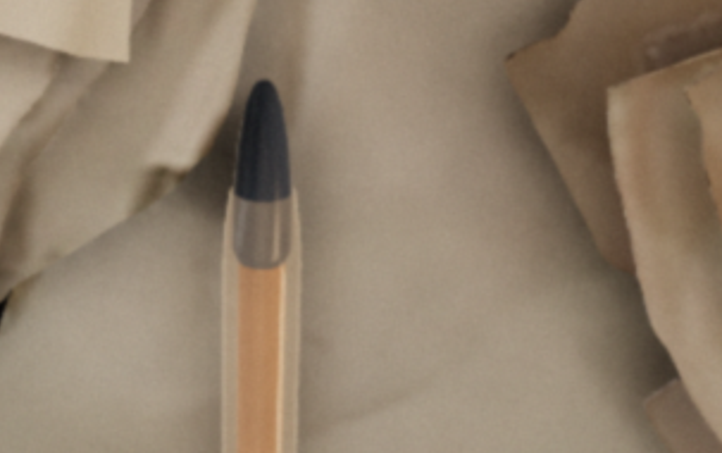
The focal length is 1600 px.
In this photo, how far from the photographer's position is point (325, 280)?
0.164 metres

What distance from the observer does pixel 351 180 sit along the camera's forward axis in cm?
16.0

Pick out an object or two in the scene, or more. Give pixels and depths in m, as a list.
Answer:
- orange pencil [265,385]: 0.159 m

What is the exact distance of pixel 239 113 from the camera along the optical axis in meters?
0.157

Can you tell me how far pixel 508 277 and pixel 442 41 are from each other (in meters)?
0.026

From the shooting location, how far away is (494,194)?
6.37 inches

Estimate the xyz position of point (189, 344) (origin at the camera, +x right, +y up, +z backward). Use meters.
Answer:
(-0.018, -0.012, -0.166)

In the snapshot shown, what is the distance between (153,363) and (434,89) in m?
0.041

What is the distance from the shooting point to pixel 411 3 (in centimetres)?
15.4

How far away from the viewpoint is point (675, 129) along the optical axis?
0.473 feet

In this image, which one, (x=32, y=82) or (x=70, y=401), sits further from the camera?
(x=70, y=401)

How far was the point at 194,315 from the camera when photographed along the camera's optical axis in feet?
0.542

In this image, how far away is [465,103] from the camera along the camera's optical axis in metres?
0.158

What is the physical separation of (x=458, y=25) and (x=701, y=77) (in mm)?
26

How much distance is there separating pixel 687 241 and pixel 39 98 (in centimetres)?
6.0

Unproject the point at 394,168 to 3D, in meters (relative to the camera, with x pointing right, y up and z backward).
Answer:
(0.003, 0.006, -0.160)
